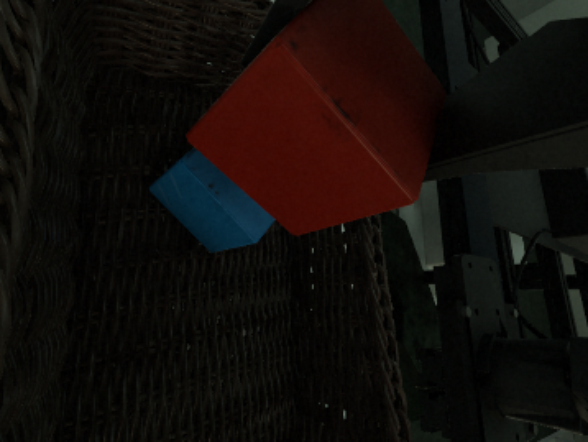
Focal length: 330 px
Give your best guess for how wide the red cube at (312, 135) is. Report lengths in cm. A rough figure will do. About 5 centimetres
